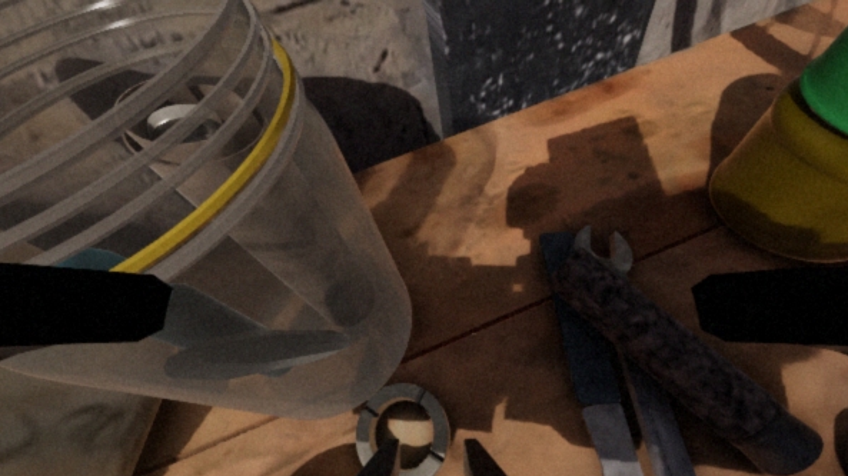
| the flat wrench seen at (x=595, y=386) ahead of fingertips along the approach axis (cm) | 3.5 |
| the mottled dark cylinder seen at (x=604, y=293) ahead of fingertips along the approach axis (cm) | 3.2 |
| the silver notched ring ahead of fingertips along the approach axis (cm) | 4.0 |
